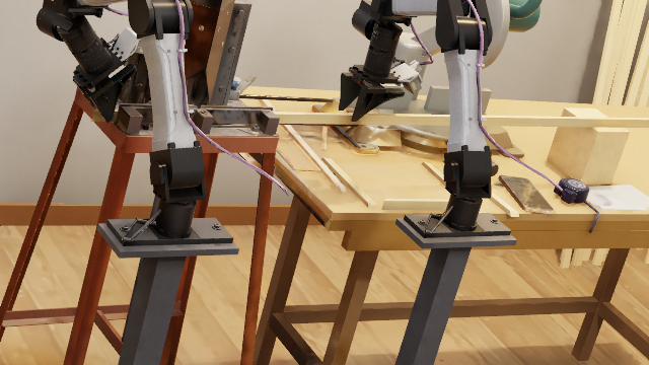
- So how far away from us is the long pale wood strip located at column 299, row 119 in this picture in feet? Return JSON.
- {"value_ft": 10.4}
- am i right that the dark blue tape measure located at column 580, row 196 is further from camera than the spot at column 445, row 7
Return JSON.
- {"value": true}
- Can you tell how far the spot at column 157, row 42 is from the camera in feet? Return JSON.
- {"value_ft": 8.5}
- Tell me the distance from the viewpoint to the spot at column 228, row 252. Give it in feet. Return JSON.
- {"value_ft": 8.7}
